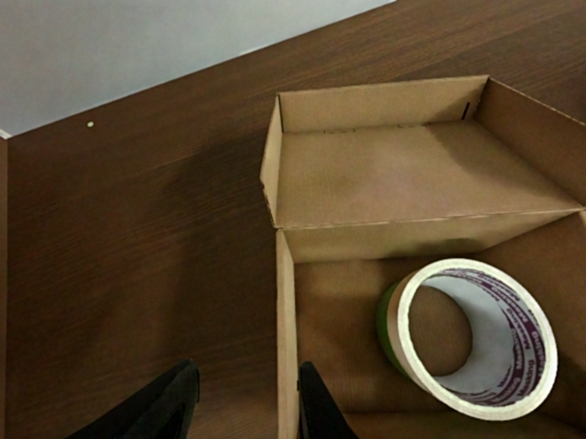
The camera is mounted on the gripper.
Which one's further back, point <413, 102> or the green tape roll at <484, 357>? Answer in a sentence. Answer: The farther one is point <413, 102>.
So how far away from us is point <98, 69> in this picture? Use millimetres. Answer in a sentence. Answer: I'd estimate 325mm.
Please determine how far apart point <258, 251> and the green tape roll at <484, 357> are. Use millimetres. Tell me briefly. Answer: About 212mm, straight-line.
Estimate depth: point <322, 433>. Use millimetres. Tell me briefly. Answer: 48mm, roughly.
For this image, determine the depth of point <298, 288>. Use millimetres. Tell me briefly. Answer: 243mm from the camera.
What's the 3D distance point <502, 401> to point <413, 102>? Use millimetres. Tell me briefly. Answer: Around 236mm.
